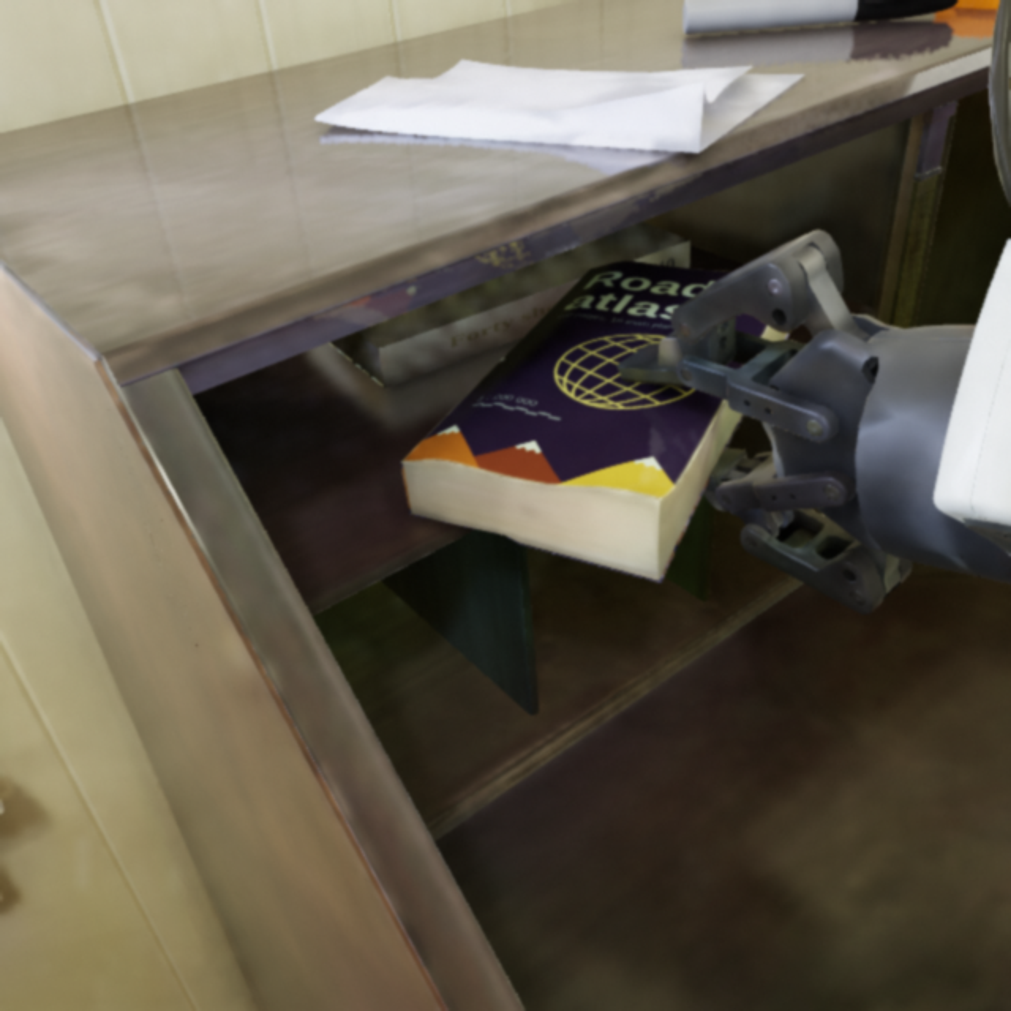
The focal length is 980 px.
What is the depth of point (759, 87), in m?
0.42
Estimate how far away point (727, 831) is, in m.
0.42
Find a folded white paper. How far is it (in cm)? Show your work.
Position in the image: (711, 98)
Opposite edges: (341, 101), (757, 110)
Size in pixels = sqrt((757 - 341)**2 + (110 - 101)**2) = 416 px
True size ~ 17.8 cm
Depth = focal length * true size / size in pixels = 980 * 17.8 / 416 = 41.9 cm
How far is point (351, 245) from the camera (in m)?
0.31
